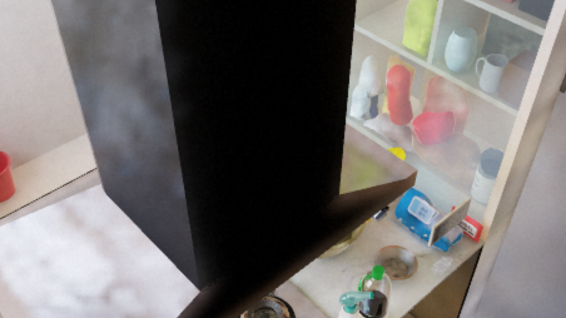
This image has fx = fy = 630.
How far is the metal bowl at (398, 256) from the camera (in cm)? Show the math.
True span ≈ 13.7 cm
Edge pixels: (381, 248), (411, 275)
Span in the image = √((411 − 381)² + (275 − 248)²) = 40 px
Depth = focal length × true span ÷ span in the image = 630 × 13.7 ÷ 40 = 215.8 cm
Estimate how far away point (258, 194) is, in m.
1.07
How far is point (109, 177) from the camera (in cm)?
120.1
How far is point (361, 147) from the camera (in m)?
1.54
